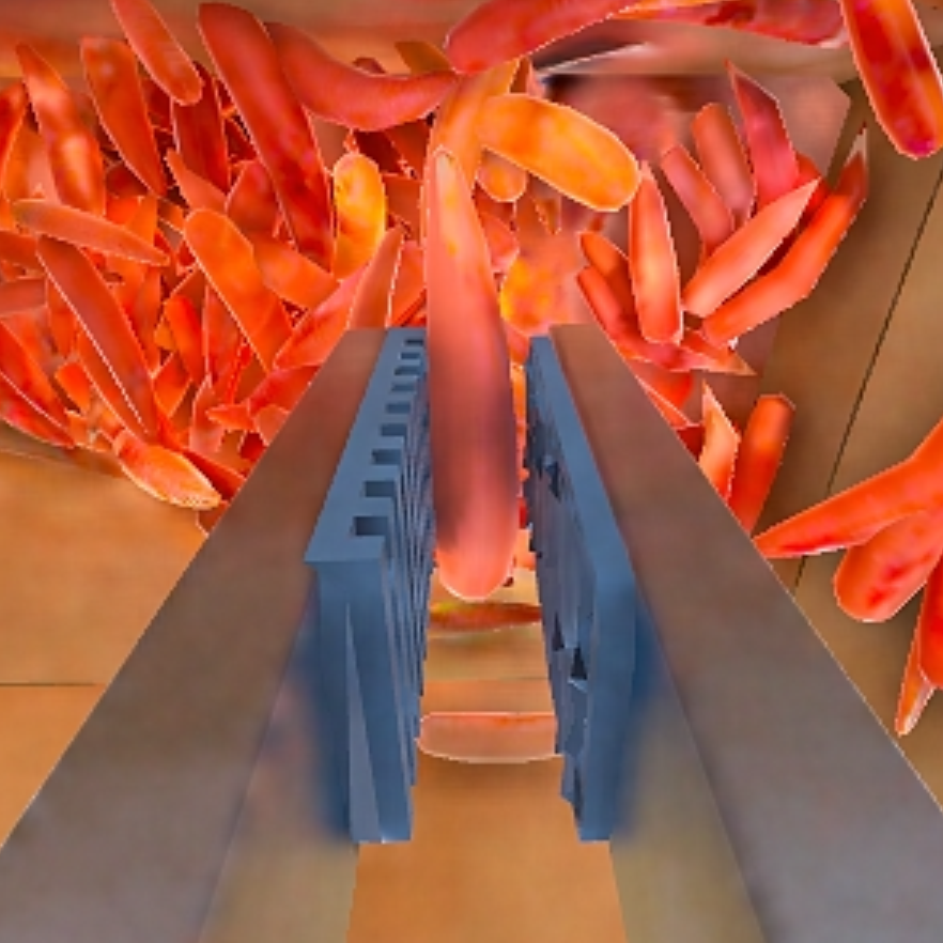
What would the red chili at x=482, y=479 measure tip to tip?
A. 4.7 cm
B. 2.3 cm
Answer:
A
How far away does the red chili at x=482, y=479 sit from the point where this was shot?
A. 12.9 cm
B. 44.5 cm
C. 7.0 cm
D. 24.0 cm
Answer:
C
